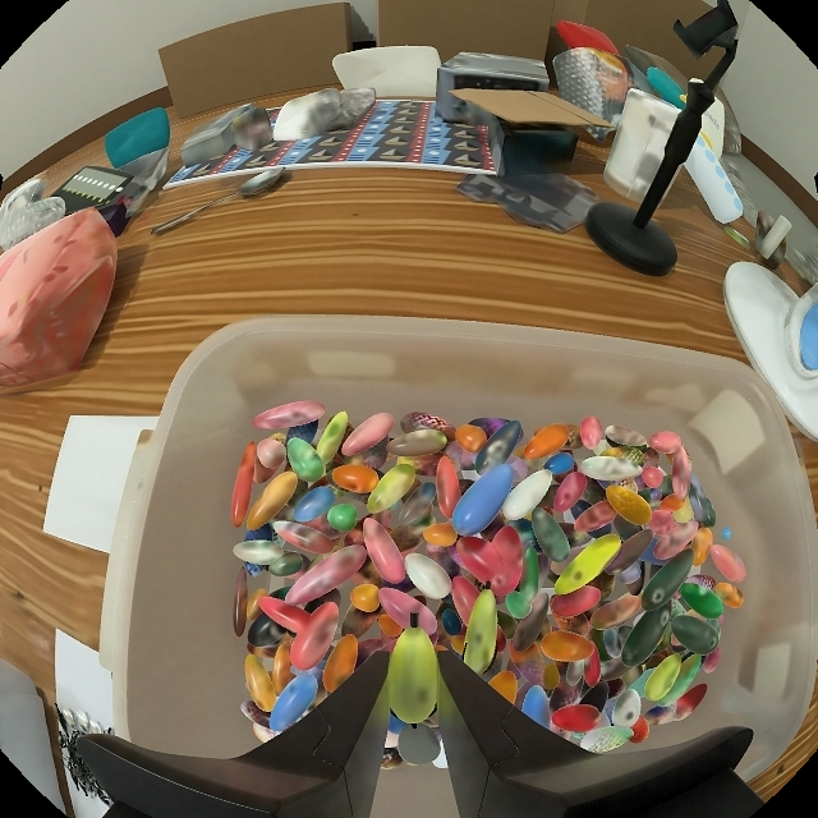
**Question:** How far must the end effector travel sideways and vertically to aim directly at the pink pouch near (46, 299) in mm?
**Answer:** The move is 308 millimetres to the left and 169 millimetres up.

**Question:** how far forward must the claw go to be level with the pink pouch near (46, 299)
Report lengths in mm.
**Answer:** 100 millimetres forward.

